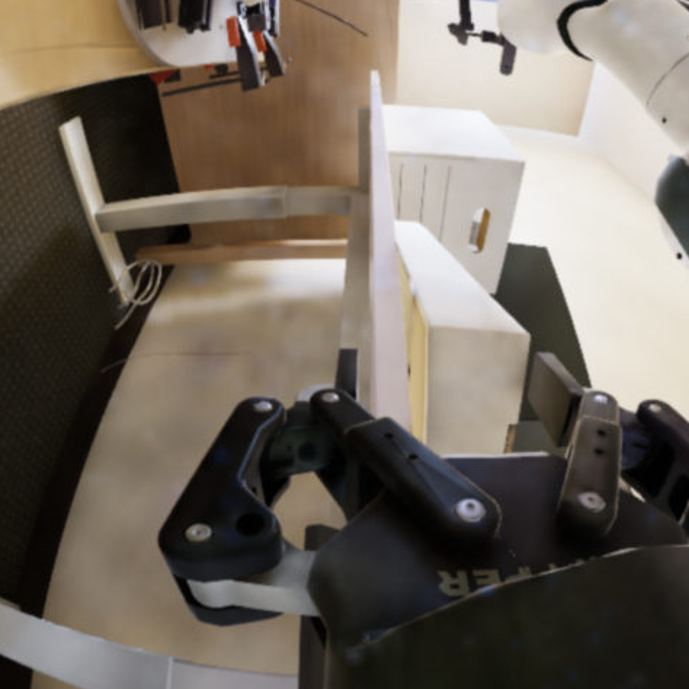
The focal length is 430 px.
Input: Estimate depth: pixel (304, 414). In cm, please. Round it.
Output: I'd say 12 centimeters.
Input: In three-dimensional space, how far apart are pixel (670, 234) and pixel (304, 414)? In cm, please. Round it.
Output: Roughly 27 centimeters.
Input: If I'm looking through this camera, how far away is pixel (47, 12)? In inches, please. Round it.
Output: The depth is 5 inches.
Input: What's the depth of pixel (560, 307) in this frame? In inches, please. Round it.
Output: Approximately 43 inches.
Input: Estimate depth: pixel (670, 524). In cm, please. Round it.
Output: The camera is 7 centimeters from pixel (670, 524).
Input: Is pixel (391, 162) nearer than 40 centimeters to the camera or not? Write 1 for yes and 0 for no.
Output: 0
